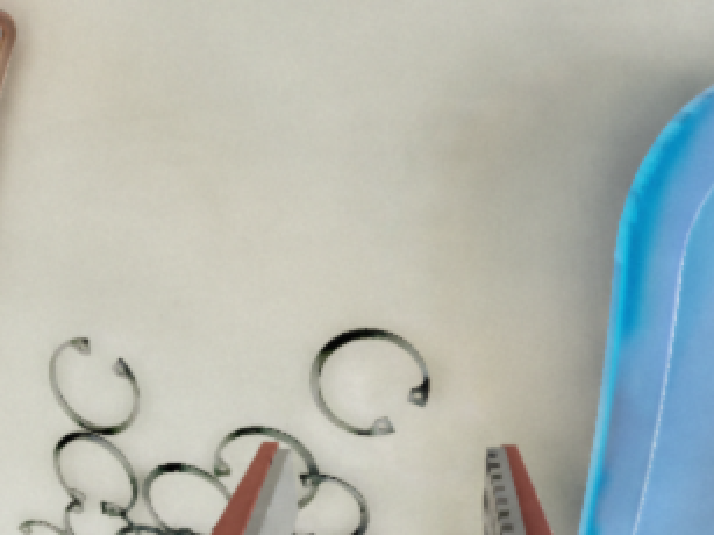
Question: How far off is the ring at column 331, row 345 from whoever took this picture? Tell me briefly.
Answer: About 16.9 centimeters.

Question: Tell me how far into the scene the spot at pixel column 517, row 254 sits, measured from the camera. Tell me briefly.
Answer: Roughly 15.9 centimeters from the viewpoint.

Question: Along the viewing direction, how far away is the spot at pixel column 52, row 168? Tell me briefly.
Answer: Somewhere near 16.5 centimeters.

